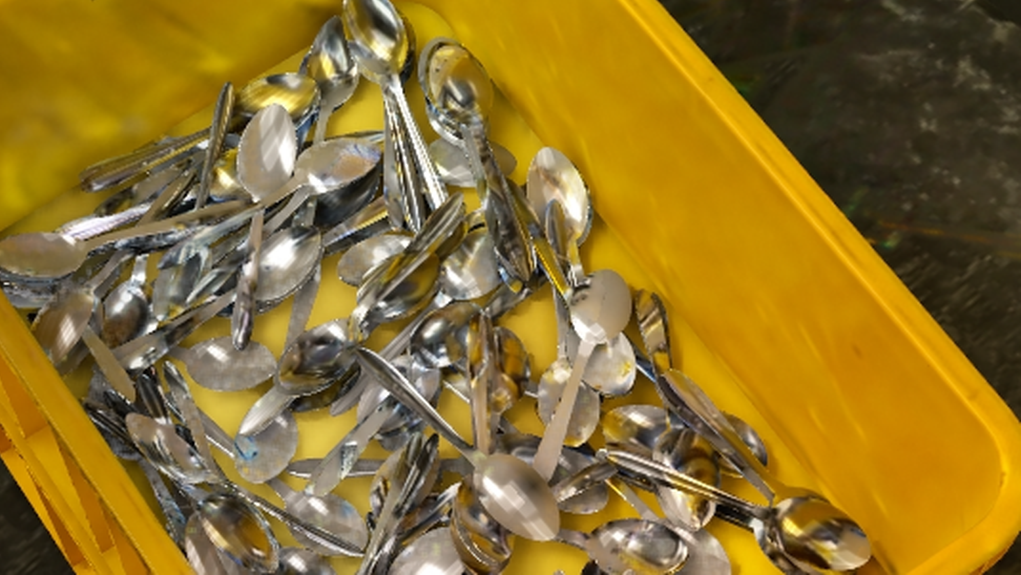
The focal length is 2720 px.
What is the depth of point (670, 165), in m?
1.71
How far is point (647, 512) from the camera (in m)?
1.75
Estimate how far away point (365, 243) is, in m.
1.84
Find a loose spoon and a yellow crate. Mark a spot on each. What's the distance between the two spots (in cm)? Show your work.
Loose spoon: pixel (241, 520), depth ≈ 172.3 cm
Yellow crate: pixel (65, 520), depth ≈ 176.2 cm
Offset across the image ≈ 11.6 cm
Depth offset = 176.2 - 172.3 = 3.9 cm
Total distance = √(offset across the image² + depth offset²) = √(11.6² + 3.9²) = 12.2 cm
